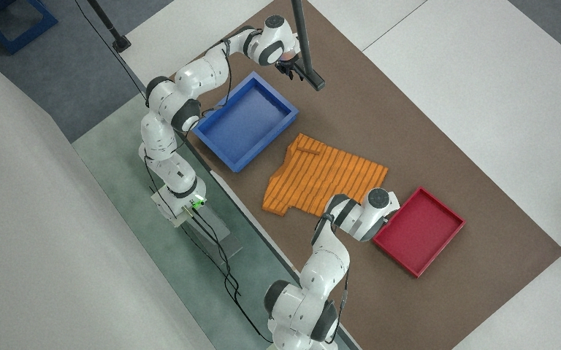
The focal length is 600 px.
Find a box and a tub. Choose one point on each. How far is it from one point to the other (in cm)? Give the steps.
Box: pixel (407, 232), depth ≈ 227.6 cm
Tub: pixel (245, 109), depth ≈ 254.6 cm
Gap across the image ≈ 80.8 cm
Depth gap = 254.6 - 227.6 = 27.0 cm
Total distance = √(gap across the image² + depth gap²) = √(80.8² + 27.0²) = 85.2 cm
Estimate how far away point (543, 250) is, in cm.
219.0
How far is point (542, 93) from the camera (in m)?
2.393
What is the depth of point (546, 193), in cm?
225.9
